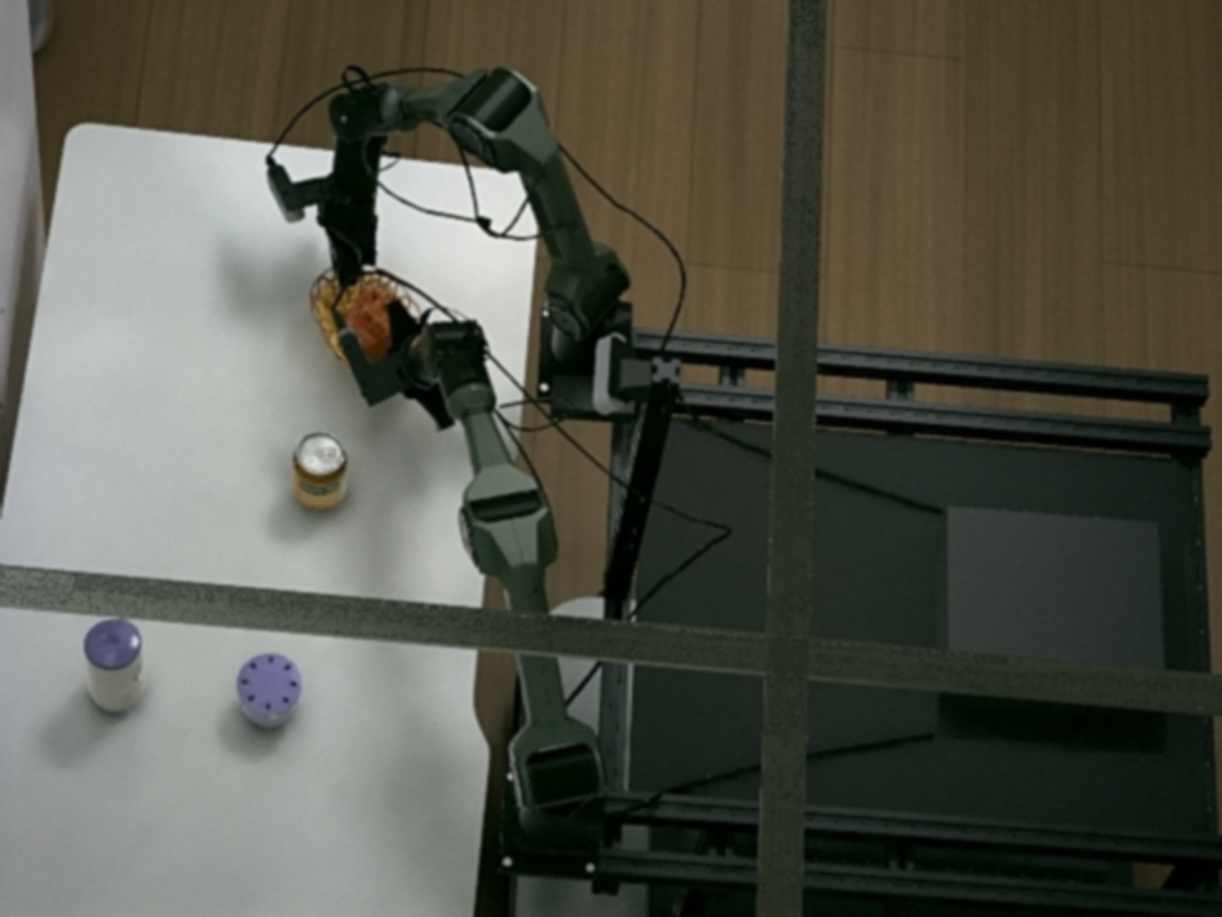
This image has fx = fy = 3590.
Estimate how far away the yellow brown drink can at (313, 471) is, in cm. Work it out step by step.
Actual span ≈ 6.2 cm
Endpoints: (292, 471), (345, 471)
Span in pixels = 345 − 292 = 53 px
Distance = focal length × actual span ÷ span in pixels = 3590 × 6.2 ÷ 53 = 420.0 cm
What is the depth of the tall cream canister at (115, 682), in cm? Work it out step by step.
Actual span ≈ 6.5 cm
Endpoints: (88, 685), (144, 679)
Span in pixels = √((144 − 88)² + (685 − 679)²) = 56 px
Distance = focal length × actual span ÷ span in pixels = 3590 × 6.5 ÷ 56 = 416.7 cm
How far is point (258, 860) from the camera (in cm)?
407.8
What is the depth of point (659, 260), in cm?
538.4
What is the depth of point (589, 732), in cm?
393.0
